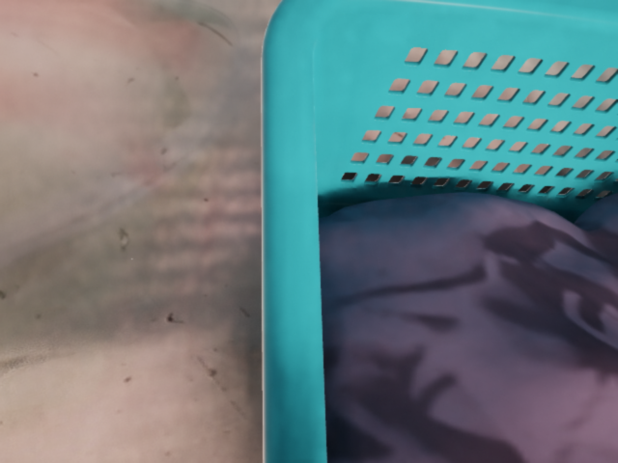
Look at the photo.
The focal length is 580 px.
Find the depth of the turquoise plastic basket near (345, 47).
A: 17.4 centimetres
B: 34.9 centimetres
A
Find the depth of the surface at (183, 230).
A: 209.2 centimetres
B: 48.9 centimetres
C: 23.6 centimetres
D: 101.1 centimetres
C
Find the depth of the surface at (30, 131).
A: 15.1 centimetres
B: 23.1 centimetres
B
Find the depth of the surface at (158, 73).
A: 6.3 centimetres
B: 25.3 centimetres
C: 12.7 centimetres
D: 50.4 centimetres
B
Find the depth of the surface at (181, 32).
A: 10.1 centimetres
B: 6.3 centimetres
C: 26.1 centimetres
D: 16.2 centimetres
C
